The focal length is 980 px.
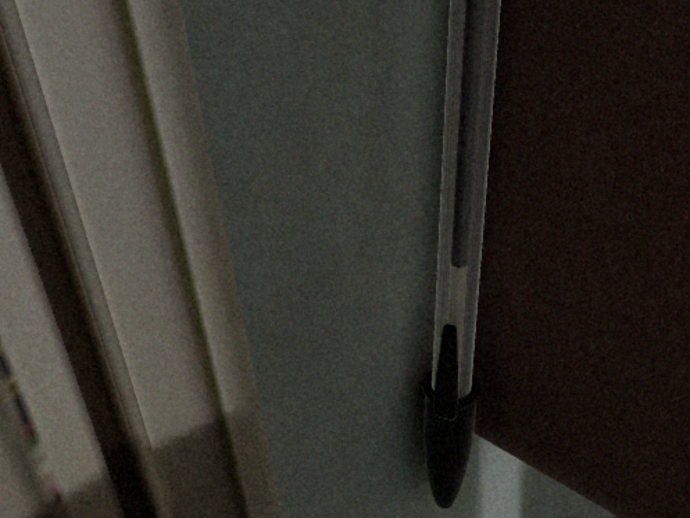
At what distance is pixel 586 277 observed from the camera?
17.0 cm

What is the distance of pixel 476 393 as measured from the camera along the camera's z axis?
0.187 meters

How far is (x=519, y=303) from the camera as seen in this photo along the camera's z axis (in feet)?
0.603

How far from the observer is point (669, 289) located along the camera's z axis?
0.159m

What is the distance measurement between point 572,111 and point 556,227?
0.023m

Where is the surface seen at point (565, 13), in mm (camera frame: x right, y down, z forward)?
(33, -37, 144)

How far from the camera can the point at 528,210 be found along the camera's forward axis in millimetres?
170

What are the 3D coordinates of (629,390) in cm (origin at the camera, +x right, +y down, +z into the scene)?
(5.0, 2.3, 17.7)

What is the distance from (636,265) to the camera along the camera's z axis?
161 millimetres

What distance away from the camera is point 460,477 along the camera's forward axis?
0.656 ft

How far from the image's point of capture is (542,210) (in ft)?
0.551

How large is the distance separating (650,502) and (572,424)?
0.019 metres

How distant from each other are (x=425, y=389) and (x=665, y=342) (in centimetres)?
4.5

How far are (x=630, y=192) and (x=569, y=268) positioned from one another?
0.071ft

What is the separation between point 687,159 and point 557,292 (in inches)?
1.56

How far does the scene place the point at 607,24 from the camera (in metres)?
0.141

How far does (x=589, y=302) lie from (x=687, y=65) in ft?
0.163

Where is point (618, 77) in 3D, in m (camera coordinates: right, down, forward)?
(0.040, -0.027, 0.144)
